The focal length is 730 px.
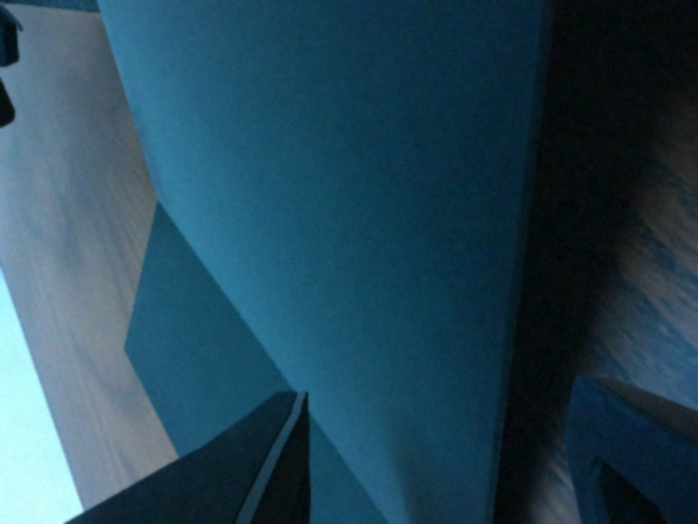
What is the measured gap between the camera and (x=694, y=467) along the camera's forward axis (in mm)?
73

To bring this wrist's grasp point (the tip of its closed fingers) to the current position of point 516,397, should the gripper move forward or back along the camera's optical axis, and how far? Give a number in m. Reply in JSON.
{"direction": "forward", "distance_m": 0.040}

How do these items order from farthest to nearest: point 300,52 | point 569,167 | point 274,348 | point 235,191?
point 274,348
point 235,191
point 569,167
point 300,52

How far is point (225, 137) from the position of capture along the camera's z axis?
0.172 metres

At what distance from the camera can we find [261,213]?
17.2 centimetres

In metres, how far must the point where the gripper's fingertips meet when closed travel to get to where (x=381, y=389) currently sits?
0.035

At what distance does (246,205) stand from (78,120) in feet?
0.772

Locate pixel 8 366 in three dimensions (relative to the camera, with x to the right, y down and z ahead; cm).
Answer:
(-24.9, 7.6, 53.5)

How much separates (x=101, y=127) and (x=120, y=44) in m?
0.124

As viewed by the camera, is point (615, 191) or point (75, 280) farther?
point (75, 280)

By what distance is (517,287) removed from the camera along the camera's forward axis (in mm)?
90

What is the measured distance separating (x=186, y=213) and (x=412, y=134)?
0.171 m

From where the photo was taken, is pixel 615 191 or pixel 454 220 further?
pixel 615 191

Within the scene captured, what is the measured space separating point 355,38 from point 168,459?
0.239m

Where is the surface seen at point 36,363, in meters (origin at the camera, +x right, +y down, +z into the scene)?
(-0.194, 0.063, 0.453)

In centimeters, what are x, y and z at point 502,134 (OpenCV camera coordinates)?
(1.7, -1.4, 7.9)

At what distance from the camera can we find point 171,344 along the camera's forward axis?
0.287 metres

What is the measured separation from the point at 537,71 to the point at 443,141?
2.0 cm

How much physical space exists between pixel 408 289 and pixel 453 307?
0.013 metres

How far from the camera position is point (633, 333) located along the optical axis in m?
0.132

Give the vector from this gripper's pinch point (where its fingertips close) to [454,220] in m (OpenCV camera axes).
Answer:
(0.000, -0.029, -0.019)

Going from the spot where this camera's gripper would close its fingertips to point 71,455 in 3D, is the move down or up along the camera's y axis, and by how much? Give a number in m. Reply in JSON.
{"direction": "down", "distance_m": 0.082}

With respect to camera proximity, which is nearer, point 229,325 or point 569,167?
point 569,167

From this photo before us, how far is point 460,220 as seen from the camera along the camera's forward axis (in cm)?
9.4

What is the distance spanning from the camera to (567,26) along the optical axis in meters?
0.142

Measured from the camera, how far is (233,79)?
0.150m

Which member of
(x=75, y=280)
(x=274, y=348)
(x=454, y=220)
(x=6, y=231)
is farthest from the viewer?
(x=6, y=231)
